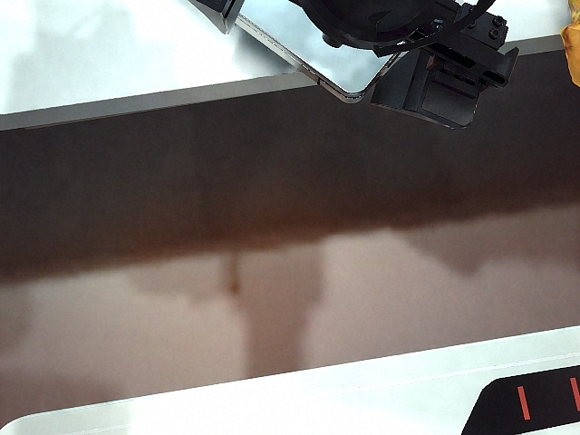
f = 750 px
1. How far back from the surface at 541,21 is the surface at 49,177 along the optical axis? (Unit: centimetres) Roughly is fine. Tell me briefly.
76 cm, approximately.
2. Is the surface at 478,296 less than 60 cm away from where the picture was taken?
no
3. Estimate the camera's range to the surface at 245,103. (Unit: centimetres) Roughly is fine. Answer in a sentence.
The camera is 126 cm from the surface at 245,103.
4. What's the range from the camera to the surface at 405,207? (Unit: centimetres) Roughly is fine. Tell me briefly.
Looks like 121 cm.
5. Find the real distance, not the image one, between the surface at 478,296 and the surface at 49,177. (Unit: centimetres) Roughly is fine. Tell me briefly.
About 72 cm apart.
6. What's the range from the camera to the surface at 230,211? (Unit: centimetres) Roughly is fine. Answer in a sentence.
It's 121 cm away.
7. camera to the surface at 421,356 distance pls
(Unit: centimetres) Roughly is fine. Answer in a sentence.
Its depth is about 42 cm.
